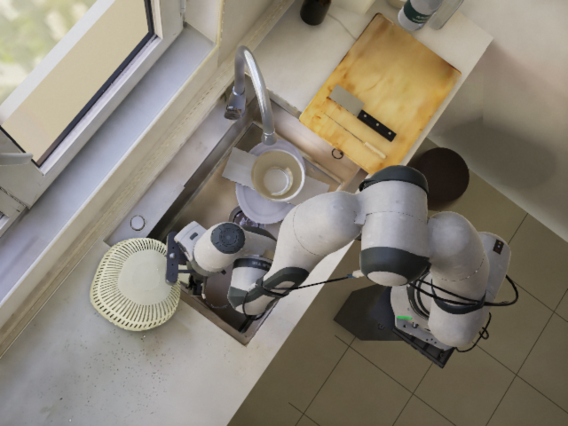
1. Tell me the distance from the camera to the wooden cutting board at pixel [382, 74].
1.81 m
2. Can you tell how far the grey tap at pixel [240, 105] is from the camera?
1.68 m
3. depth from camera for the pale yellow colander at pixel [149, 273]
1.54 m
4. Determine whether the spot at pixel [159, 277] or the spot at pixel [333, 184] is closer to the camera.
the spot at pixel [159, 277]
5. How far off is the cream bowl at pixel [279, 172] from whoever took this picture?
1.92 m
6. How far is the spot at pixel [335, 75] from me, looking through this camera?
1.79 m
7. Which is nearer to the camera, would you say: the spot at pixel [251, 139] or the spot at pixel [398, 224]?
the spot at pixel [398, 224]
